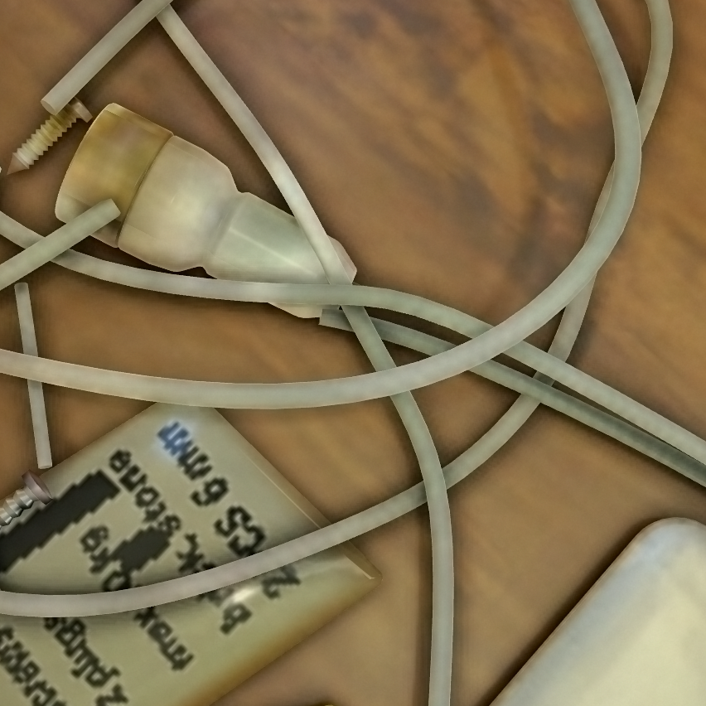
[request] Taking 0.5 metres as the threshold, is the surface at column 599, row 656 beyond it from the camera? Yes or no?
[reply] No.
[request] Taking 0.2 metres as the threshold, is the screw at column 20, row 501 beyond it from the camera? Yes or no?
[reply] Yes.
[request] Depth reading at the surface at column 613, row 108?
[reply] 0.197 metres.
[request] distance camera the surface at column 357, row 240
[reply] 0.255 metres.
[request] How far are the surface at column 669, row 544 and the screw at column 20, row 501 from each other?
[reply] 0.111 metres.
